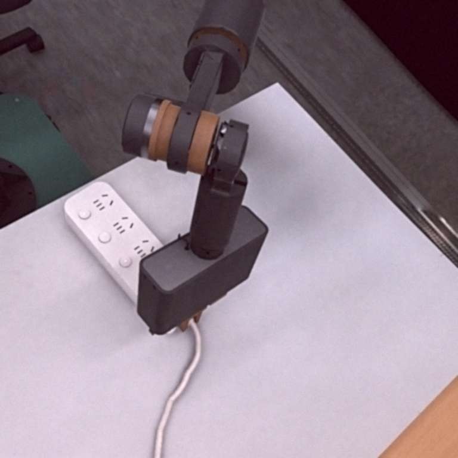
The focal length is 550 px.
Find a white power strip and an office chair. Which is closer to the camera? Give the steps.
White power strip: at (111, 220), depth: about 69.4 cm
Office chair: at (15, 40), depth: about 163.2 cm
Compare the depths: 69.4 < 163.2
Answer: white power strip
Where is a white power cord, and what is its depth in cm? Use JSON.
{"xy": [158, 432], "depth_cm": 61.0}
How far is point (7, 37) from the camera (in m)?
1.63
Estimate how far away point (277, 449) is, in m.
0.63
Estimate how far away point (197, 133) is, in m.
0.43
